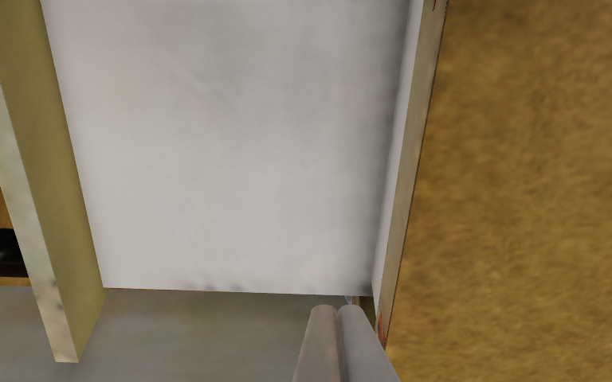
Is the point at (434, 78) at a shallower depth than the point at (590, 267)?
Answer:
yes
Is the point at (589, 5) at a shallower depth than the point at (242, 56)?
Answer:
yes
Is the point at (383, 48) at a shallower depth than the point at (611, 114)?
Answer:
no
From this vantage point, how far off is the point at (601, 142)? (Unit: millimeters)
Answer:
around 242 mm
